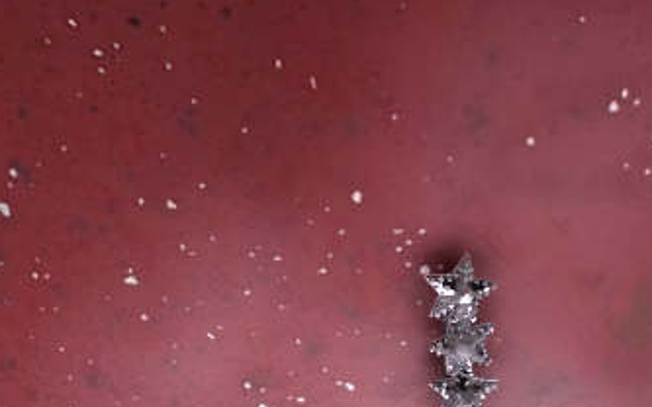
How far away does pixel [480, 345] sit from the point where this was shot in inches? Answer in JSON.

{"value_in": 4.7}

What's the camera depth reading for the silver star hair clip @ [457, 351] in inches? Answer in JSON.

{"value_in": 4.7}

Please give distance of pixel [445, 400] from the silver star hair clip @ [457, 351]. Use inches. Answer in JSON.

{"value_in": 0.7}

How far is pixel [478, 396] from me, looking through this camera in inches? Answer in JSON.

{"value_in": 4.8}

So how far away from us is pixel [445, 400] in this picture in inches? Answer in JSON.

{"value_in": 4.9}

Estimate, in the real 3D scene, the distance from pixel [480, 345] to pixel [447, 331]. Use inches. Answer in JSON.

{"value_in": 0.4}

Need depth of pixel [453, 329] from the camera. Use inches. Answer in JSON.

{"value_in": 4.6}

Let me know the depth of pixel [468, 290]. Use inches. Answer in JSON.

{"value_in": 4.5}

